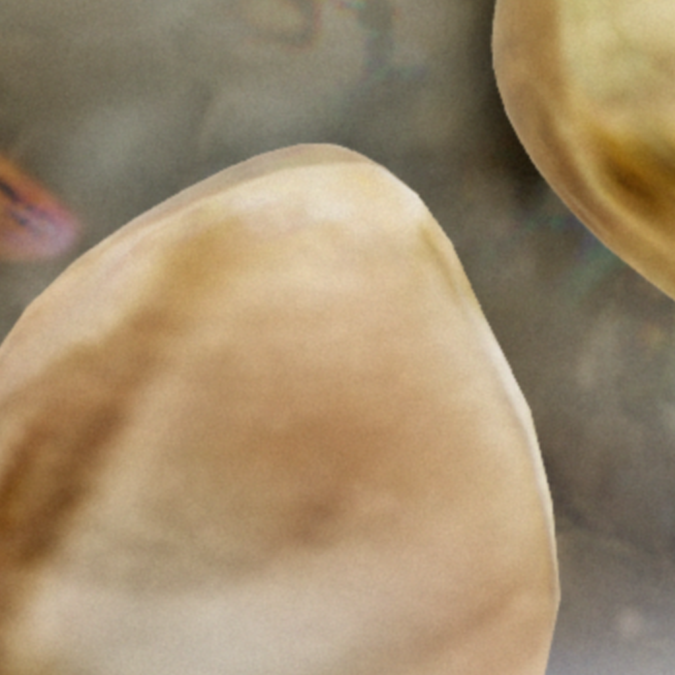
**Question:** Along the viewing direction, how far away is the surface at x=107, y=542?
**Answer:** 6.3 centimetres.

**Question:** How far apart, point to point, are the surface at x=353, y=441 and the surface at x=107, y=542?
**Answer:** 2.1 centimetres.

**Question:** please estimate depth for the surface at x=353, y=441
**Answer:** 6.7 centimetres.

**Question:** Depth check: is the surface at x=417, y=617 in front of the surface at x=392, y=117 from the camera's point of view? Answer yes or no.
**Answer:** Yes.

